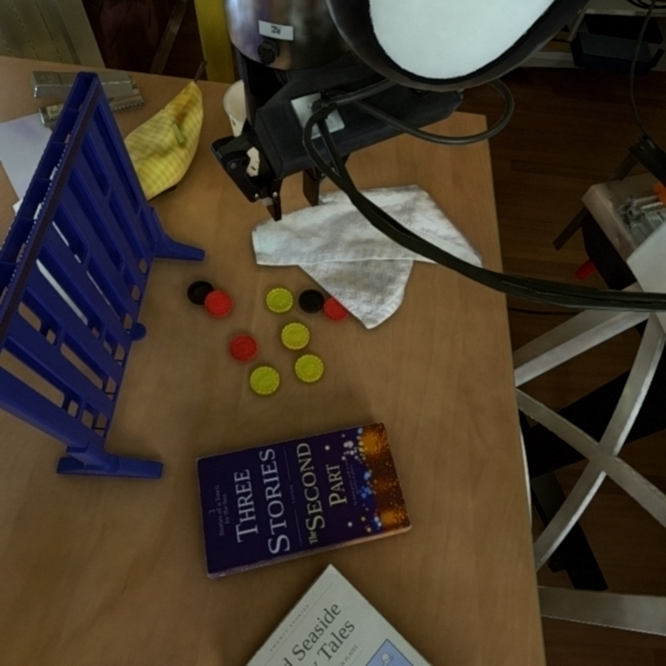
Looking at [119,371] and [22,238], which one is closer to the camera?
[22,238]

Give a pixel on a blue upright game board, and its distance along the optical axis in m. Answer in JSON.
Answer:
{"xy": [96, 214], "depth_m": 0.405}

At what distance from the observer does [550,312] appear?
1.34 m

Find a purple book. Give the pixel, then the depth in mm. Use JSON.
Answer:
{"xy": [316, 488], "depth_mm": 454}

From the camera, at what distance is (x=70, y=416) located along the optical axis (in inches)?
14.42

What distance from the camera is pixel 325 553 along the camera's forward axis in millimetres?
454

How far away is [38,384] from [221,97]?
49.3cm

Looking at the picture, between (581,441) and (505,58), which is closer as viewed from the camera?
(505,58)

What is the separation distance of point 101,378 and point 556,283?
1.320 feet

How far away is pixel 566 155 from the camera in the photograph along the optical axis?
1.81 metres

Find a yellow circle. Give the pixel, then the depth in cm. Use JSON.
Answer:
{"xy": [260, 383], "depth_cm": 52.1}

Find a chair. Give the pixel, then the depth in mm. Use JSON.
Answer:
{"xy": [630, 402], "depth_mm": 556}

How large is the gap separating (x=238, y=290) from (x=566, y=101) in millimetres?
1977

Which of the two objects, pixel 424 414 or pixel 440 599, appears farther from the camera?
pixel 424 414

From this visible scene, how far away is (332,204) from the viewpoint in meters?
0.64

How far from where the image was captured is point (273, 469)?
458 millimetres

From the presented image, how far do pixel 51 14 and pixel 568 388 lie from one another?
1.67 m

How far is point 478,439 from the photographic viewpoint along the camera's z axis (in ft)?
1.70

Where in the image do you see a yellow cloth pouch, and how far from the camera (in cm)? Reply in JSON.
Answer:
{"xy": [173, 138], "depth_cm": 61.5}

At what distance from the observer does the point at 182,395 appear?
511mm

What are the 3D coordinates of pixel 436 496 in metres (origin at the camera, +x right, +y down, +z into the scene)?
(0.107, 0.169, 0.487)

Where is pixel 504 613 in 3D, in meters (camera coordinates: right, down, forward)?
(0.162, 0.265, 0.444)
